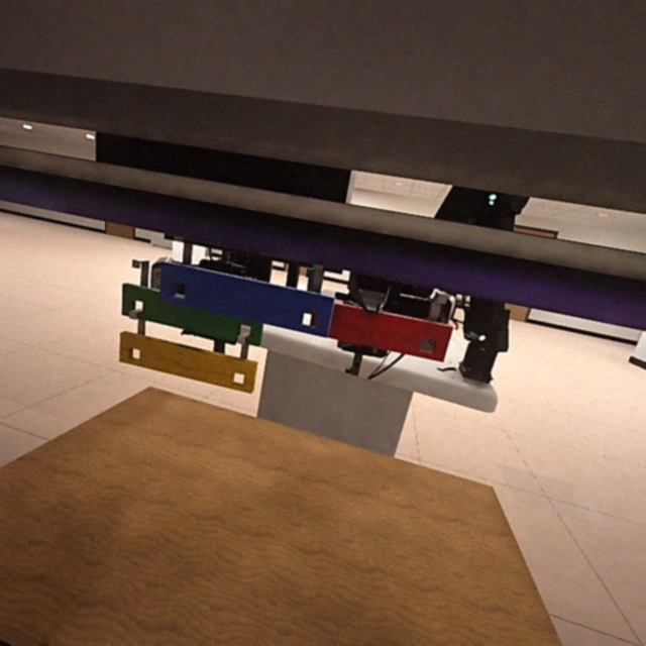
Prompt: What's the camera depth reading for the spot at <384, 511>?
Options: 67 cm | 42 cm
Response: 42 cm

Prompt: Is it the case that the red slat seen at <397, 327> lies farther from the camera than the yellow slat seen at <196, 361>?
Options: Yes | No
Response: No

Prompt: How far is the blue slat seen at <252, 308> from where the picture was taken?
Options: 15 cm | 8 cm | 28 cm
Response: 28 cm

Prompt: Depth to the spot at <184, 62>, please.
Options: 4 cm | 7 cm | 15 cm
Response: 15 cm

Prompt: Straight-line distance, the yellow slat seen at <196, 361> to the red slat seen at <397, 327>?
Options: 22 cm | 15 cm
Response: 22 cm

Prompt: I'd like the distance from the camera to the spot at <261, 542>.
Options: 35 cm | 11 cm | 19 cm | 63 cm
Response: 35 cm

